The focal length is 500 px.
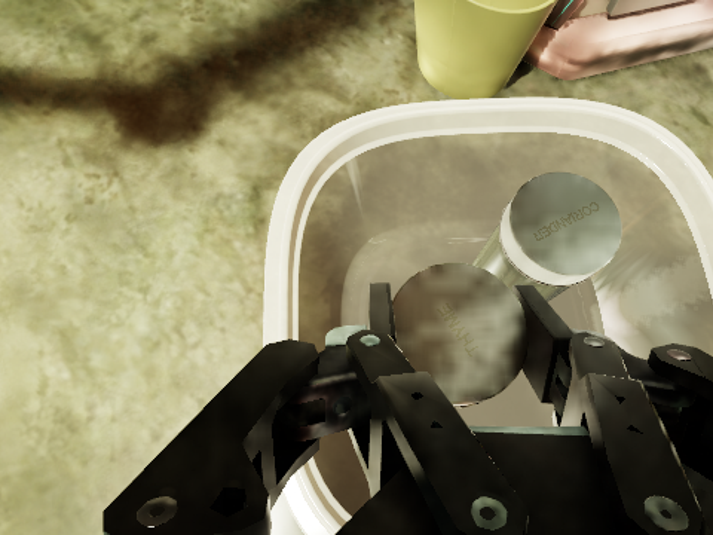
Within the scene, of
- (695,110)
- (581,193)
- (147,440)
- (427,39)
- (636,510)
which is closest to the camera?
(636,510)

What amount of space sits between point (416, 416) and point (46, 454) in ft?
0.794

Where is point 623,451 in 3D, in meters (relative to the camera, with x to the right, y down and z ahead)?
(0.044, 0.031, 0.081)

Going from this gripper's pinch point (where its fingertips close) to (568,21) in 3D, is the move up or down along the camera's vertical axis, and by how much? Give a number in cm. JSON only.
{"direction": "up", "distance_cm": 16.0}

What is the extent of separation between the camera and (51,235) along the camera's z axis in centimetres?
28.8

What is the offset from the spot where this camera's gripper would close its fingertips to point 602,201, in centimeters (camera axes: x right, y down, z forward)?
(6.5, -4.0, 2.0)

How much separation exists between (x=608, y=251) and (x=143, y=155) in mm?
260

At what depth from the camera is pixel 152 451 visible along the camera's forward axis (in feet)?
0.825

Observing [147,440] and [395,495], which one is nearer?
[395,495]

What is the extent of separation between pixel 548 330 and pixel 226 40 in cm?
29.0

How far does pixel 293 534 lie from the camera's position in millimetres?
239

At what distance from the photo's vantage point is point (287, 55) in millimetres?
323

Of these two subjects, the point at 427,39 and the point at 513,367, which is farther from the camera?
the point at 427,39

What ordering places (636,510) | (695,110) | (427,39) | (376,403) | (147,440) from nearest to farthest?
1. (636,510)
2. (376,403)
3. (147,440)
4. (427,39)
5. (695,110)

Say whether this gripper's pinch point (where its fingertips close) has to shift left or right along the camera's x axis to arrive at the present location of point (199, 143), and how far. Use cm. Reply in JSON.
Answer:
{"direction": "left", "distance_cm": 12.6}

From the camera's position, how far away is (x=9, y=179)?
299 mm

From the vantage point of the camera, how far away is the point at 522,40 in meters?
0.260

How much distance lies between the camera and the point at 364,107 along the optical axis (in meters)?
0.311

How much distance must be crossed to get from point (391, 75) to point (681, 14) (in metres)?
0.176

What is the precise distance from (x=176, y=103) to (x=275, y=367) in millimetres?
256

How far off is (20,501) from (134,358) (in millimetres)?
82

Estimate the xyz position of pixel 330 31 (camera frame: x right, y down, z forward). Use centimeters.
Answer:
(-1.7, -15.6, 32.9)

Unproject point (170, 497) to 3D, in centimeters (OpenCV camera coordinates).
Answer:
(-2.9, 3.5, 7.7)

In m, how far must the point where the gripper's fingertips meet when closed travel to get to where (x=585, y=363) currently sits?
0.062

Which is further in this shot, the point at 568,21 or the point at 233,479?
the point at 568,21

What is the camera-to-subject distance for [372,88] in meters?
0.315

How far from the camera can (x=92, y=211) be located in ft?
0.958
